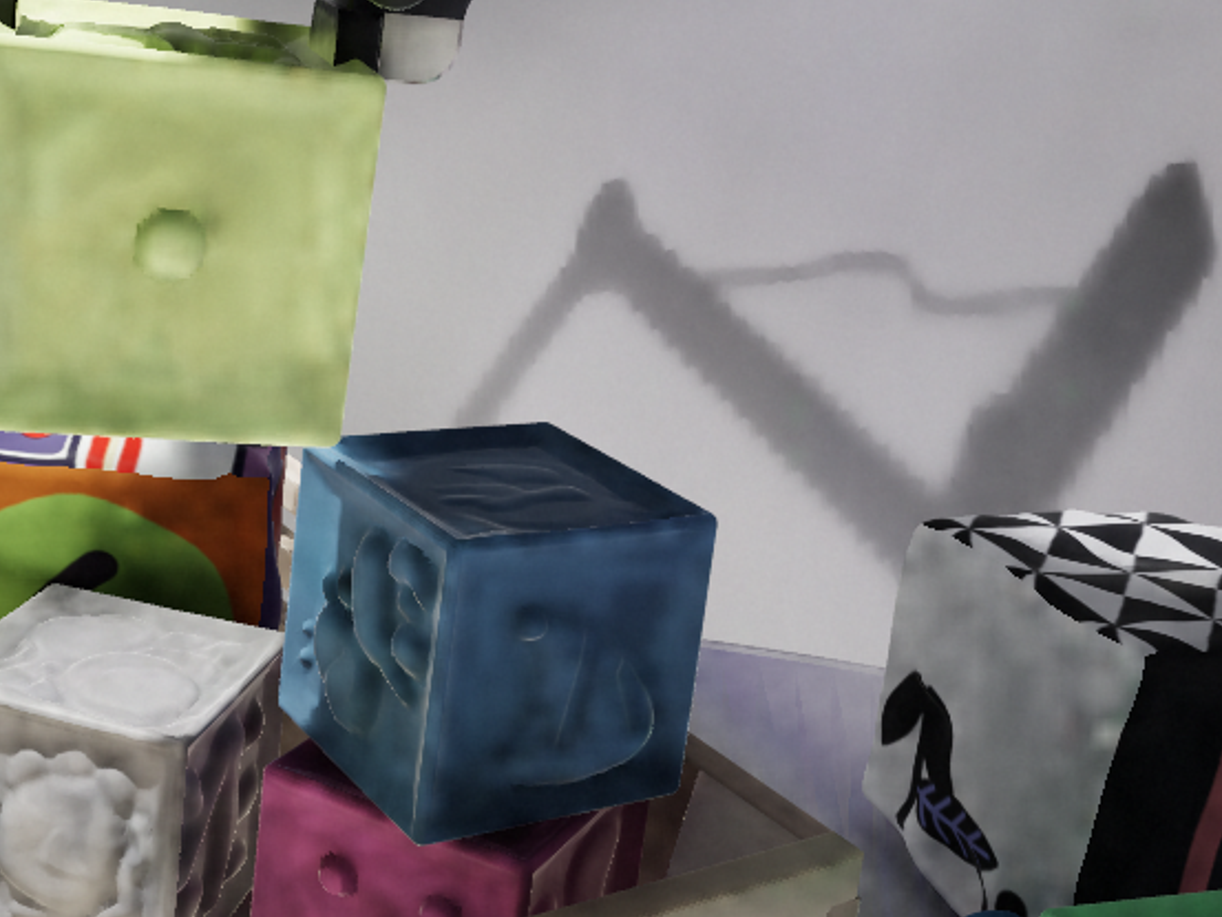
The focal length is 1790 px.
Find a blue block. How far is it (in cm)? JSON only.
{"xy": [489, 619], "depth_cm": 28.9}
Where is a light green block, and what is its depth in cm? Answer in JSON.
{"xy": [204, 275], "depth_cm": 24.5}
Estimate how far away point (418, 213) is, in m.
1.419
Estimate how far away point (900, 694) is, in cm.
41.5
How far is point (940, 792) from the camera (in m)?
0.398
